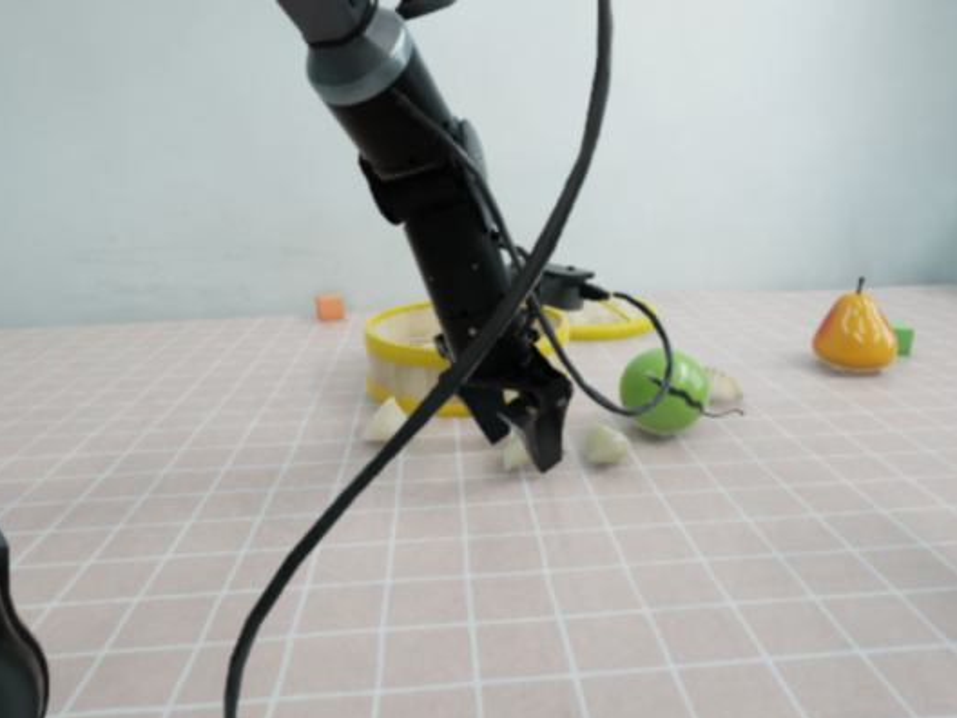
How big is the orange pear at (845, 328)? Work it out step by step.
Real span ≈ 8.0 cm
Edges: (832, 304), (870, 371)
Span in the image = √((870 − 832)² + (371 − 304)²) = 77 px
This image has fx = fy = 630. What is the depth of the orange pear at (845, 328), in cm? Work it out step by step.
Depth = focal length × real span / span in the image = 630 × 8.0 / 77 = 65.5 cm
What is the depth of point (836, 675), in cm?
29.6
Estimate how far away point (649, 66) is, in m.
0.930
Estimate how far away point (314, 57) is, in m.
0.305
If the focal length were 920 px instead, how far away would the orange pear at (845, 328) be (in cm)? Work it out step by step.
Depth = focal length × real span / span in the image = 920 × 8.0 / 77 = 95.6 cm
